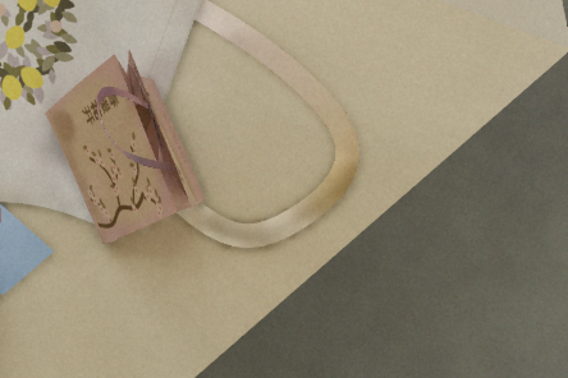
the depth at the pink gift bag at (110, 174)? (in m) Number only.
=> 1.26
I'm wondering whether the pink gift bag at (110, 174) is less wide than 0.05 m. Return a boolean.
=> false
